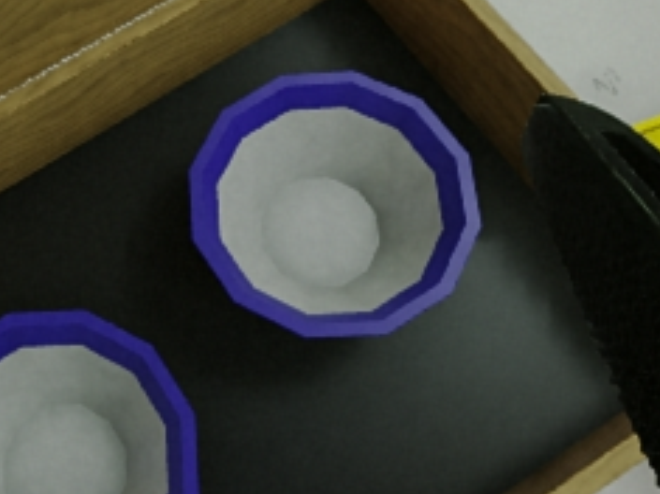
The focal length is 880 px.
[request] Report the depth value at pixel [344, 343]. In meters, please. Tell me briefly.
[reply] The estimated depth of pixel [344, 343] from the camera is 0.290 meters.
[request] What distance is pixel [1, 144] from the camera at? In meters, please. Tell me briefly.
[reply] Pixel [1, 144] lies at roughly 0.263 meters from the camera.
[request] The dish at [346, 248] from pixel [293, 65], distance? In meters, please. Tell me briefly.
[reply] A straight line from the dish at [346, 248] to pixel [293, 65] would be 0.073 meters long.
